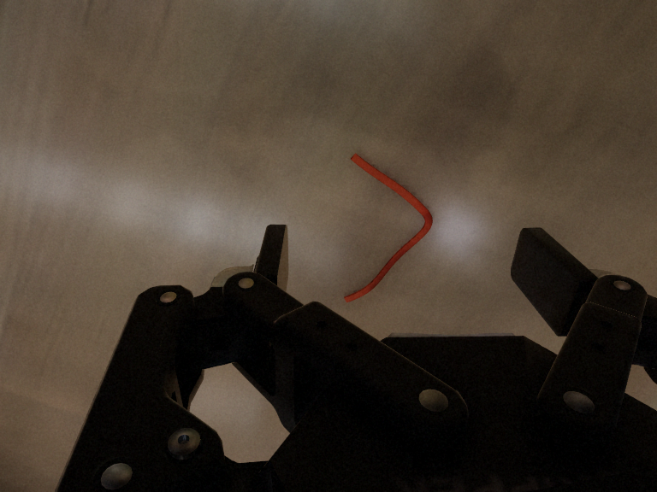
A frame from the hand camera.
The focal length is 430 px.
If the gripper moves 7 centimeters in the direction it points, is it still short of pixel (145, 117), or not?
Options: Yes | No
No
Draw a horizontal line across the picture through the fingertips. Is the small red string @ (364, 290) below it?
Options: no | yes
yes
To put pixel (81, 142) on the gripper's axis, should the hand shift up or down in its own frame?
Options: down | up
up
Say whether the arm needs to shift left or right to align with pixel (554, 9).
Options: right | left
right
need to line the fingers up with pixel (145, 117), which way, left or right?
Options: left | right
left
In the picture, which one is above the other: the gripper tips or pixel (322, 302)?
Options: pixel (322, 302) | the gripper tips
the gripper tips
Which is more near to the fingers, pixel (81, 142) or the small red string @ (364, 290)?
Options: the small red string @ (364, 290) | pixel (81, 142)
the small red string @ (364, 290)
